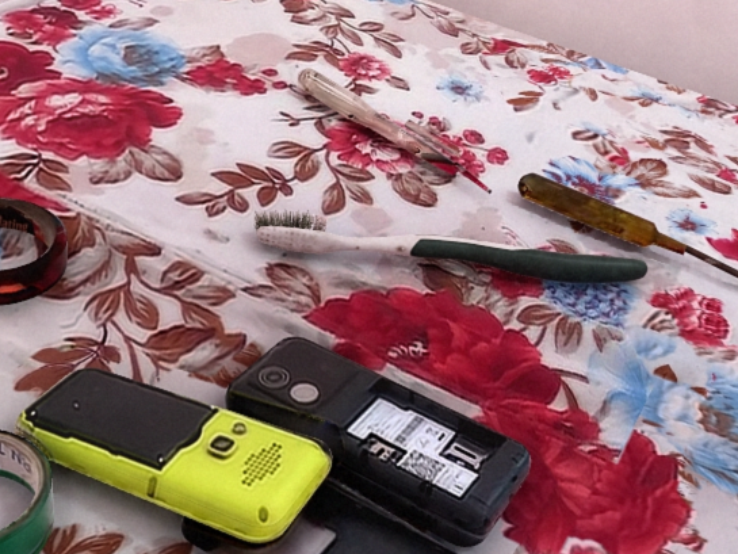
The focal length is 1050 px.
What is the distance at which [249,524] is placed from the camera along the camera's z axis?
13.05 inches

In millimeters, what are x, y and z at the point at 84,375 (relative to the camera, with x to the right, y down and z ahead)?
(-101, 35, 384)

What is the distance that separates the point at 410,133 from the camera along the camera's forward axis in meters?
0.579

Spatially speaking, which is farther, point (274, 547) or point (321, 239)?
point (321, 239)

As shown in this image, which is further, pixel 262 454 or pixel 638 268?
pixel 638 268

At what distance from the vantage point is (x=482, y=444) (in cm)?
38.3

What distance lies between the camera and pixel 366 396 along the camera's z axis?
0.397 m

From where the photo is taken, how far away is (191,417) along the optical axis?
37.0 cm

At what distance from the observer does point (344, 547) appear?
0.343 metres

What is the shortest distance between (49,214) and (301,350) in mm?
128

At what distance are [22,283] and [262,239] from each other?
0.104 metres

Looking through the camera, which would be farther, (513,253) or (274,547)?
(513,253)

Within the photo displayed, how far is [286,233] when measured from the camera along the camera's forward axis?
474 mm

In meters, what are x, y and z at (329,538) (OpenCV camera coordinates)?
(-0.012, 0.084, 0.346)

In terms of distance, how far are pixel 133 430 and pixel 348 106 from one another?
281 mm

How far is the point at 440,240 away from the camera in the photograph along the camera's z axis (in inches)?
19.17

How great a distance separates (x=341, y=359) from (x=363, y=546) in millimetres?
88
